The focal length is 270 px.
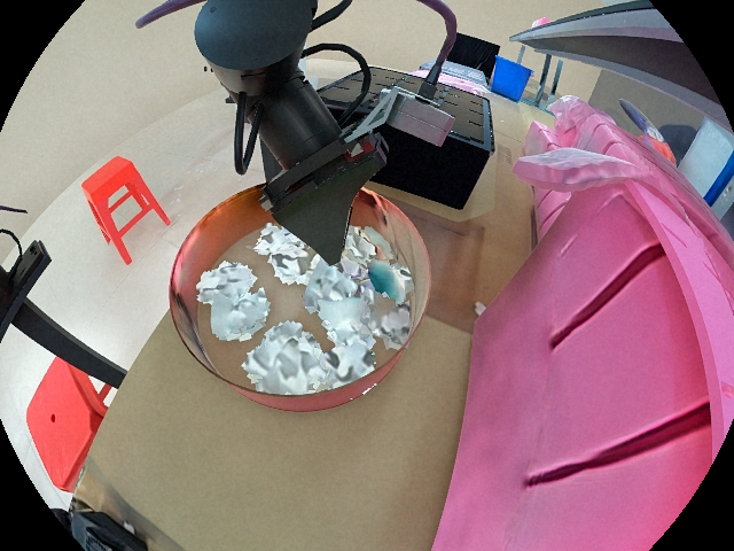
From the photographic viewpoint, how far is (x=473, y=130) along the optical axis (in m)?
0.40

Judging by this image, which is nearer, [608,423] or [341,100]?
[608,423]

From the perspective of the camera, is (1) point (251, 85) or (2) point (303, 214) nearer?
(1) point (251, 85)

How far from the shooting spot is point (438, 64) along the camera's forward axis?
0.16 m

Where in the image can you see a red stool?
[115, 180]

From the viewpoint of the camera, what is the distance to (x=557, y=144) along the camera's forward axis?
49.6 centimetres

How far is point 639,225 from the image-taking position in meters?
0.09

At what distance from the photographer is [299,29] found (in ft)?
0.28

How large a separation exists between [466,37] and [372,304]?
198.6 centimetres

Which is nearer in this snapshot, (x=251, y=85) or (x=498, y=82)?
(x=251, y=85)

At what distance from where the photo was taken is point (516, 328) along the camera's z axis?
7.95 inches

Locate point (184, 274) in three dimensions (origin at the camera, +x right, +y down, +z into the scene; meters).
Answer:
(-0.209, -0.001, 0.261)

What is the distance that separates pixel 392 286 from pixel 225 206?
0.771ft

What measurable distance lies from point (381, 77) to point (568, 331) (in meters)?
0.65

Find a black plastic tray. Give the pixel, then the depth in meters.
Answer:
(457, 101), 0.487 meters

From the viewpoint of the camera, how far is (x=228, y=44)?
0.260ft

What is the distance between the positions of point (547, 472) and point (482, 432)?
0.324 ft

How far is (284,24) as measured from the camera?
83 mm

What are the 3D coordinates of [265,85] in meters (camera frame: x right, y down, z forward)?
(-0.058, -0.108, 0.121)
